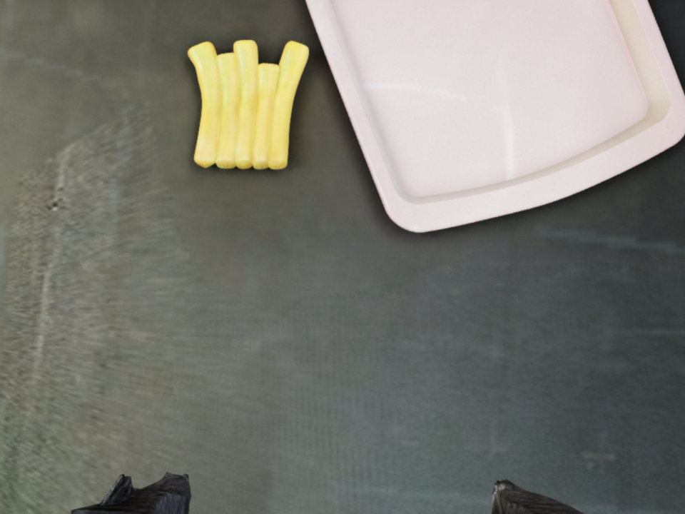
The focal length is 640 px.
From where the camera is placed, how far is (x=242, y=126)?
0.288m

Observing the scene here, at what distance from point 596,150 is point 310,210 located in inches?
5.27

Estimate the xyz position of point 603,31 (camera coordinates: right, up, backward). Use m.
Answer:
(0.124, 0.107, -0.314)

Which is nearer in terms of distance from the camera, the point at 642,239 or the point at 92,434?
the point at 92,434

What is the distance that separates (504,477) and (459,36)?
0.204 m

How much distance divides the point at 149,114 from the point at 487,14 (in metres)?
0.167

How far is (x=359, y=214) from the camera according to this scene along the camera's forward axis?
300 millimetres

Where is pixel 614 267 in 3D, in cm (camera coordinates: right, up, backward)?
(12.5, -0.5, -30.5)

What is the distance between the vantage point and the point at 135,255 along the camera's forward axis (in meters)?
0.291

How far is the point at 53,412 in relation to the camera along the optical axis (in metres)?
0.282

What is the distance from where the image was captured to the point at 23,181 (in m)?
0.291

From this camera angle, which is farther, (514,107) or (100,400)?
(514,107)

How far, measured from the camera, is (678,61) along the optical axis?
0.317 meters

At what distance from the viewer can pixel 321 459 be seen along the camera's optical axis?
287 millimetres

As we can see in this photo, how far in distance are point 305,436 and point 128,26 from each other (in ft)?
0.688

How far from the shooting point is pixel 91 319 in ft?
0.941

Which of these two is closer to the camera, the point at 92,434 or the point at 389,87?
the point at 92,434
